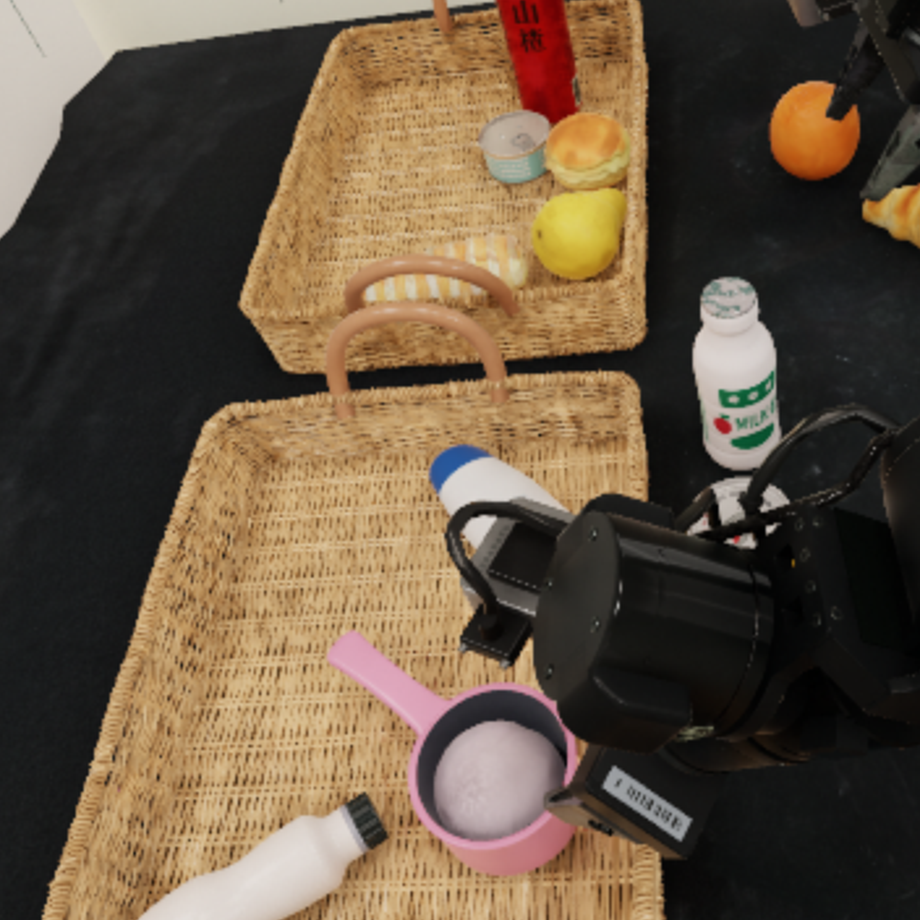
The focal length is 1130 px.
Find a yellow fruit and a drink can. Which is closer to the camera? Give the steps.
Yellow fruit: at (586, 226), depth ≈ 80.4 cm
Drink can: at (542, 30), depth ≈ 91.8 cm
Compare the depths: 80.4 < 91.8
Closer: yellow fruit
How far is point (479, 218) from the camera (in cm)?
92.3
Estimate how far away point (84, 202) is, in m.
1.029
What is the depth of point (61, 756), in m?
0.659
